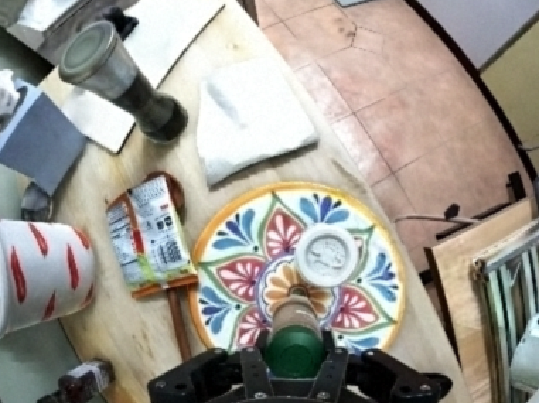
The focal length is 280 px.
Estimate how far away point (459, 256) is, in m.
0.391
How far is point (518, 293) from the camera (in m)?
0.380
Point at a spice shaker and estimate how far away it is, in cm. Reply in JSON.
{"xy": [303, 311], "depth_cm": 22.3}
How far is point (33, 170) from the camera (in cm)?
24.6
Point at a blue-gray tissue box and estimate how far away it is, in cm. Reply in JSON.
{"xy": [48, 133], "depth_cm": 24.6}
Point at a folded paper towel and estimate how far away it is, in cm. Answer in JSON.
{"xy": [273, 126], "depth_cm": 32.1}
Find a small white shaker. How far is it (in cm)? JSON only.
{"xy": [330, 260], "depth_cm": 21.1}
